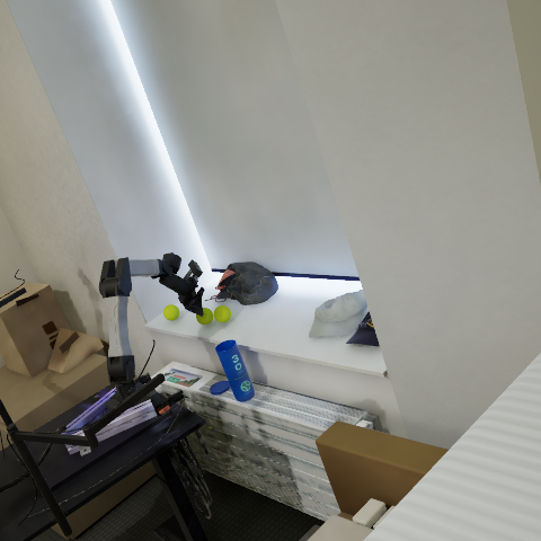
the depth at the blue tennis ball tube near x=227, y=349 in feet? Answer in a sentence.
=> The scene depth at the blue tennis ball tube near x=227, y=349 is 8.3 ft.
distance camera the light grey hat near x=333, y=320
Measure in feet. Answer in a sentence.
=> Judging by eye, the light grey hat near x=333, y=320 is 7.9 ft from the camera.
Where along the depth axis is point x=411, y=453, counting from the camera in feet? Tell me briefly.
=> The z-distance from the camera to point x=411, y=453 is 6.1 ft.
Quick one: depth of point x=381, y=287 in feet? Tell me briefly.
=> Point x=381, y=287 is at a depth of 6.4 ft.
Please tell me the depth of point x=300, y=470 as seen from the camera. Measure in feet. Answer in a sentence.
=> From the viewpoint of this photo, point x=300, y=470 is 8.0 ft away.
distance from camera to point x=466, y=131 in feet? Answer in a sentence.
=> The estimated depth of point x=466, y=131 from the camera is 5.1 ft.
